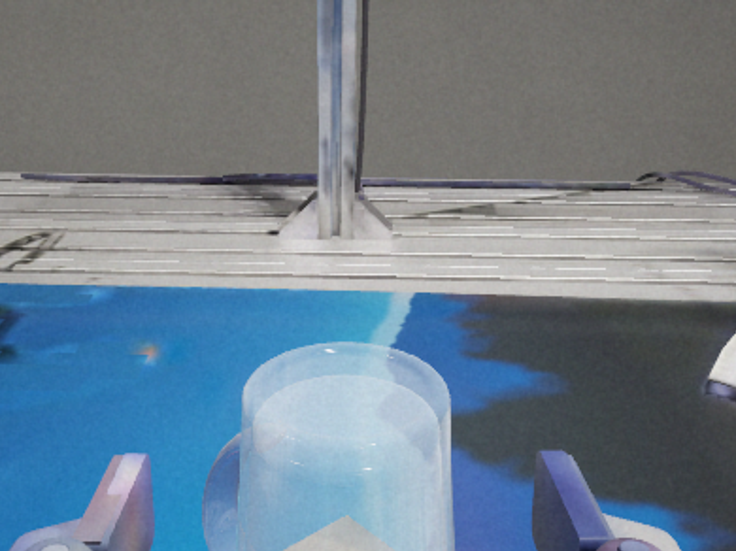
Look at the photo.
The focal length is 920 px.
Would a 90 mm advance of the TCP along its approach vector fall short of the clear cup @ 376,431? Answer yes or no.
no

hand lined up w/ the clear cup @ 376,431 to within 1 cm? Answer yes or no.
no

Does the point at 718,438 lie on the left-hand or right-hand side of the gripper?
Right, I think.

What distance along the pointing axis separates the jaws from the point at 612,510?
Roughly 201 mm ahead of the tips.

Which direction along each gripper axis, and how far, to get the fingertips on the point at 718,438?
Using the gripper's own axes, the move from the fingertips to the point at 718,438 is 207 mm to the right, 122 mm down and 263 mm forward.

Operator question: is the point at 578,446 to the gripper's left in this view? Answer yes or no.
no

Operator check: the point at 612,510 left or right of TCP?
The point at 612,510? right.

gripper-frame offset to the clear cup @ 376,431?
It's 11 mm to the right, 20 mm down and 60 mm forward.

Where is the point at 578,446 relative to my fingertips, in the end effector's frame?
The fingertips will meet the point at 578,446 after a gripper-frame move of 129 mm to the right, 122 mm down and 256 mm forward.

